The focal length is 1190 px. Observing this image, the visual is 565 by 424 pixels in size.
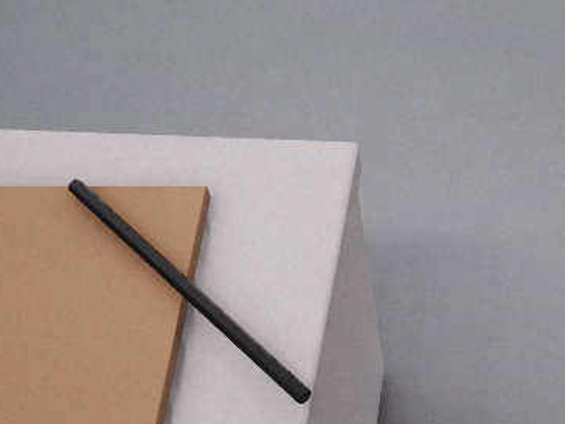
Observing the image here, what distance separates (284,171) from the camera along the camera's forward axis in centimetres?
90.9

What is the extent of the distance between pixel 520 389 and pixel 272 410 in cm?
48.4

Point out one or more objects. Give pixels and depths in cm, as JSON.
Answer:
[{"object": "black rod", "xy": [267, 365], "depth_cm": 79.1}]

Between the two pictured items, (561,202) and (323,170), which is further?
(561,202)

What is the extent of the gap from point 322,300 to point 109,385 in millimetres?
158

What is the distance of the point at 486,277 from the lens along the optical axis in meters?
1.292

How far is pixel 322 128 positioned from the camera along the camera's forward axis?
4.726 ft

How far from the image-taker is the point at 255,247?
0.877 meters

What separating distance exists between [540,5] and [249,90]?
38.7 cm

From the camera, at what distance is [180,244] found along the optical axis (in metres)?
0.868

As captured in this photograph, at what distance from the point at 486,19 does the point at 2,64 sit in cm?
63.5

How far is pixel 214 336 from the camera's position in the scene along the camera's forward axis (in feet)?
2.766

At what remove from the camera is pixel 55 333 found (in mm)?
846

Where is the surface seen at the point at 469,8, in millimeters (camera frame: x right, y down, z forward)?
(240, -261, 1511)

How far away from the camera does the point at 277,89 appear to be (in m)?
1.485

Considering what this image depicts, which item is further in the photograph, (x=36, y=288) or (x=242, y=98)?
(x=242, y=98)

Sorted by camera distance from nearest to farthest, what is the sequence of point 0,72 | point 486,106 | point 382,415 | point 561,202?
point 382,415 → point 561,202 → point 486,106 → point 0,72

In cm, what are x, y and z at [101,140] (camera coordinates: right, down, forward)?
(-14.5, -5.7, 96.1)
